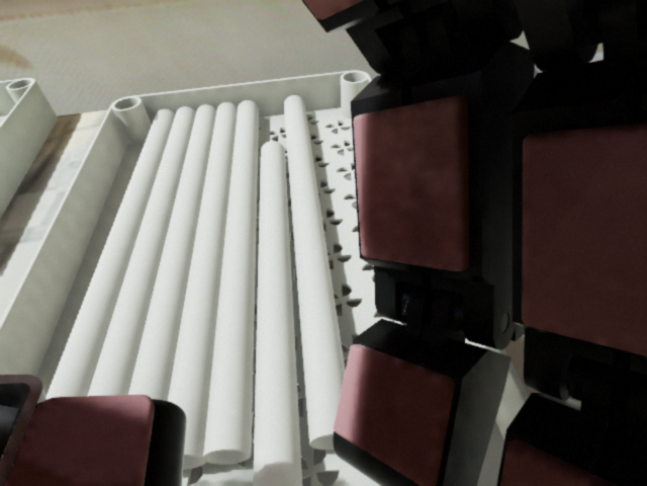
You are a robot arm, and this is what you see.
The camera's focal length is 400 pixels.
Of point (401,402) and the white tube located at (317,334), the lower depth value goes to point (401,402).
Point (164,371) appears at a camera distance of 13 centimeters.
Point (219,261) lies at roughly 16 centimeters from the camera.
In this image, the depth of point (515,23) is roughly 7 centimeters.
